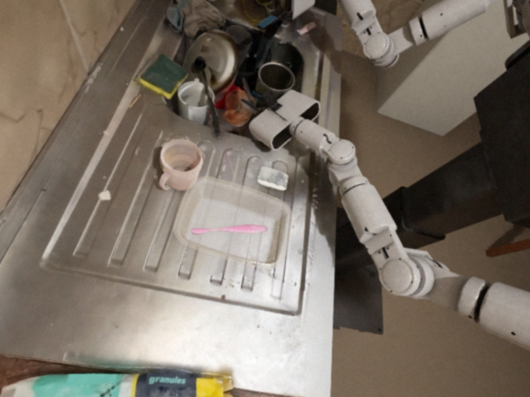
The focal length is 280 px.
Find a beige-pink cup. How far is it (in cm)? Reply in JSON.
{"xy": [186, 169], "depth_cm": 64.0}
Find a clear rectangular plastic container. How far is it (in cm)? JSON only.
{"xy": [208, 194], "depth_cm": 60.9}
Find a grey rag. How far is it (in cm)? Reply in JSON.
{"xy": [203, 10], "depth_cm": 81.1}
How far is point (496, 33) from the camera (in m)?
1.614
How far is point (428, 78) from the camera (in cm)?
192.9
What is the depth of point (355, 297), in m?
1.260
